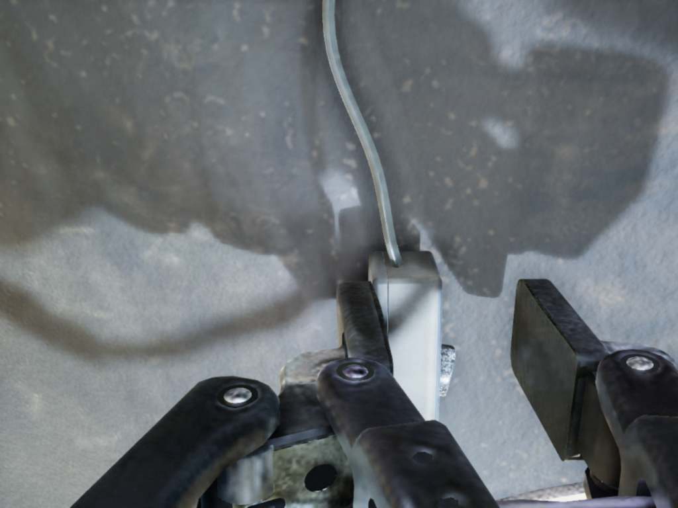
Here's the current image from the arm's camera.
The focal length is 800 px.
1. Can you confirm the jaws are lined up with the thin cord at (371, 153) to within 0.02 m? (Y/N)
N
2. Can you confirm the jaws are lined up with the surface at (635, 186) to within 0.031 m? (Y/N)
N
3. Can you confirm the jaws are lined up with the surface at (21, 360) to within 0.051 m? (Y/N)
N
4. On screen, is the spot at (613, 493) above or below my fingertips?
The spot at (613, 493) appears below the fingertips in the picture.
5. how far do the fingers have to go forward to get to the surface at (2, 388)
5.2 cm or so.
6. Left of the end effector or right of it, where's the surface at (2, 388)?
left
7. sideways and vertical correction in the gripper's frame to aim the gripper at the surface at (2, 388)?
Go 11.5 cm left and 4.3 cm down.
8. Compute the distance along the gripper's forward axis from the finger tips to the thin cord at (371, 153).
Around 0.6 cm forward.
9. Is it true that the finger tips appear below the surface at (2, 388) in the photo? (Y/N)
N.
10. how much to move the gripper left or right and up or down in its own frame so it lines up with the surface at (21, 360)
Shift 10.6 cm left and 3.0 cm down.
